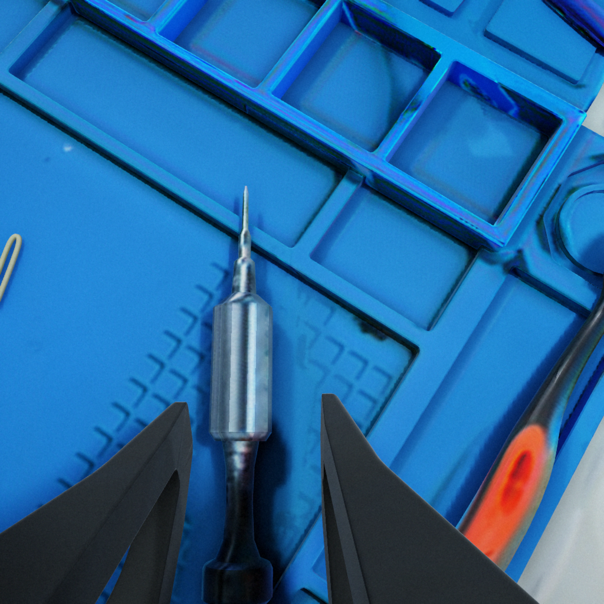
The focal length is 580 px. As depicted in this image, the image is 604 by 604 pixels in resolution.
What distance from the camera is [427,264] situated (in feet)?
0.54

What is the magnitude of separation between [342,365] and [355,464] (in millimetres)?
70

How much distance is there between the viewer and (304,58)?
0.17 metres

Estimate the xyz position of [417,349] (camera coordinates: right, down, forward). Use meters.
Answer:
(0.032, 0.013, 0.158)

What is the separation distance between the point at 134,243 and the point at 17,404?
5.4 cm

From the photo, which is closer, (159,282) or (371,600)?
(371,600)

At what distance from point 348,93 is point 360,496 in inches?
5.27

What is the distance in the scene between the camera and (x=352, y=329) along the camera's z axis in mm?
161

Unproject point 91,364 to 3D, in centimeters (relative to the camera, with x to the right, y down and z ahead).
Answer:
(-5.8, 1.7, 15.8)

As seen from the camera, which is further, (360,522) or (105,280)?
(105,280)

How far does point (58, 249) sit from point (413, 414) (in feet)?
0.36

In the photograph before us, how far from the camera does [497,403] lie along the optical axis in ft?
0.51

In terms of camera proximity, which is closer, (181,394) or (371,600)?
(371,600)

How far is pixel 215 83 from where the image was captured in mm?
170

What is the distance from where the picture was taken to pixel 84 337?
0.523ft

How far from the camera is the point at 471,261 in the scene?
6.51 inches

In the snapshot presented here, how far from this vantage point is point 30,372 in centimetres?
15.7
